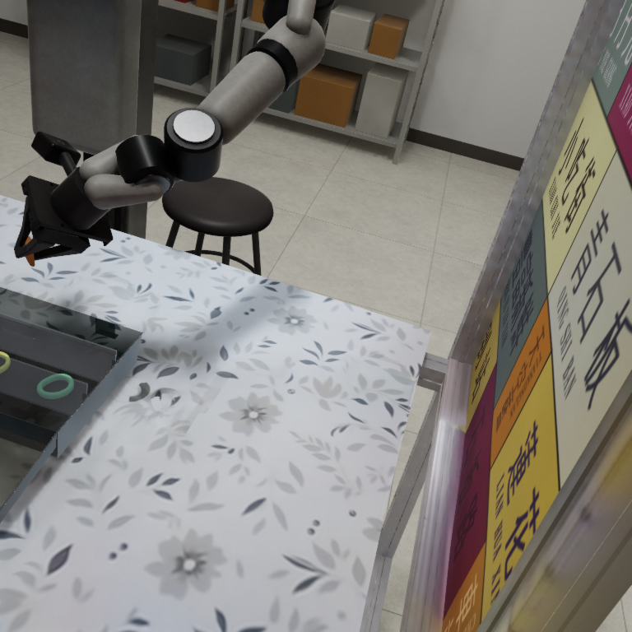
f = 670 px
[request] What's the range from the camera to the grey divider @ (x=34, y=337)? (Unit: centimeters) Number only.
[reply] 82.7
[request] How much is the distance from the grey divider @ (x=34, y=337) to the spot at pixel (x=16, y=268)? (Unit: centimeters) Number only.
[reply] 22.7
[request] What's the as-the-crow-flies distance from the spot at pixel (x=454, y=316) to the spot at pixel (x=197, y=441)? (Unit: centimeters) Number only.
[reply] 191.6
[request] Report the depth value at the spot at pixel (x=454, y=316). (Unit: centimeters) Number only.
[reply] 258.4
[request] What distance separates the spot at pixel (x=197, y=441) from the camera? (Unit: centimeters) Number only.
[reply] 79.6
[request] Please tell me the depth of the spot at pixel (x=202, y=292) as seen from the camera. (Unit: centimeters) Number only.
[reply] 104.9
